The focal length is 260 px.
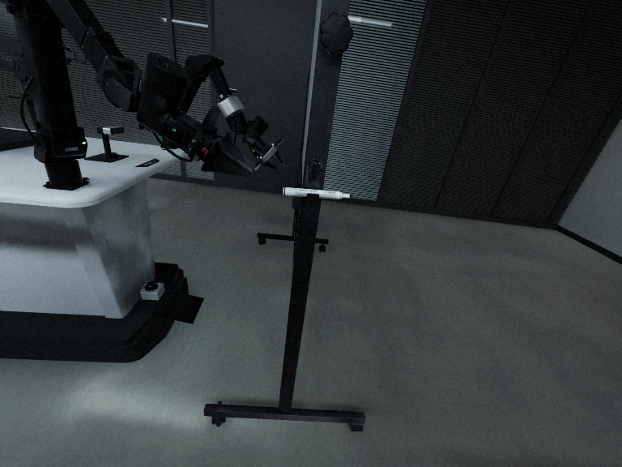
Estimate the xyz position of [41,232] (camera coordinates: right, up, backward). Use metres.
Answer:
(-0.893, 0.004, -0.868)

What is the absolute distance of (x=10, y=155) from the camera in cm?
79.8

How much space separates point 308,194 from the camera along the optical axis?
1.618ft

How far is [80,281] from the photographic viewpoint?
965 millimetres

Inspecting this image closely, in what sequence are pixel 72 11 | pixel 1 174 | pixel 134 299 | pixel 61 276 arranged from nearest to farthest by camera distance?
pixel 72 11 < pixel 1 174 < pixel 61 276 < pixel 134 299

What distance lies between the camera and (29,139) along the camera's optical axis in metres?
0.914

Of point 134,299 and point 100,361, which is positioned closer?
point 100,361

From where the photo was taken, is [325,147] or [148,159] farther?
[148,159]

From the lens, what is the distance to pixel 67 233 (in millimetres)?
876

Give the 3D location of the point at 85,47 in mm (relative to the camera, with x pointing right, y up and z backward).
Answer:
(-382, 315, -444)

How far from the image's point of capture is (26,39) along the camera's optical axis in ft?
1.574

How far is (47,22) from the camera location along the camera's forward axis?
0.479 metres

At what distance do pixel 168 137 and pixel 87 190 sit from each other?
0.356 meters

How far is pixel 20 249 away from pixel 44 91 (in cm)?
68.4

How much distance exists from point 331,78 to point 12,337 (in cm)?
133.9

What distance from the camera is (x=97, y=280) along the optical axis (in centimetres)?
93.6

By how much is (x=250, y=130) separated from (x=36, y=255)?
869 millimetres
